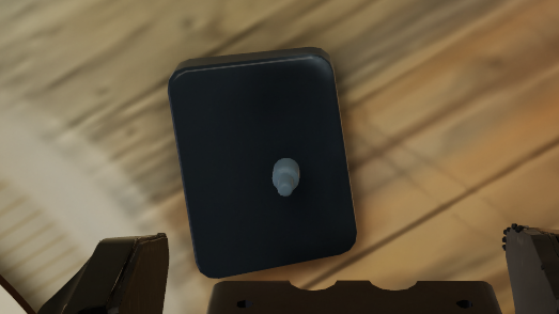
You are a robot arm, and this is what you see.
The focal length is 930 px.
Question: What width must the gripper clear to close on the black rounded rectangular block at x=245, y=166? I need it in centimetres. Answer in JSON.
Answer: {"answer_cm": 4.6}

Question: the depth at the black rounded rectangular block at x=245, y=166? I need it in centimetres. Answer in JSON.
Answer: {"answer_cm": 26.1}

